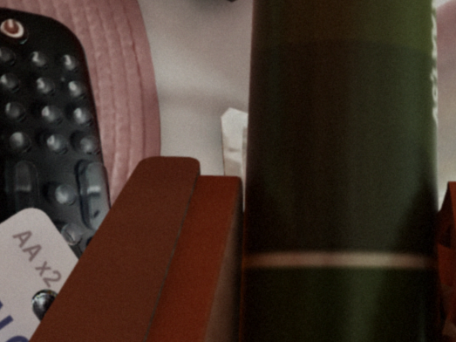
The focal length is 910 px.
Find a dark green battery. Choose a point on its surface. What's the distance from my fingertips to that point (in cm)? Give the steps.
Where the fingertips would meet: at (336, 245), depth: about 6.7 cm
Dark green battery: at (316, 14), depth: about 6.3 cm
Forward = object depth - fingertip depth = 6.3 - 6.7 = -0.4 cm
Right of the fingertips: about -0.1 cm
Down from the fingertips: about -1.7 cm
Straight-line distance = sqrt(forward^2 + right^2 + down^2) = sqrt((-0.4)^2 + (-0.1)^2 + (-1.7)^2) = 1.7 cm
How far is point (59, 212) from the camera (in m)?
0.287
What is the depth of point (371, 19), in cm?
6.3
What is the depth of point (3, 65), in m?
0.298
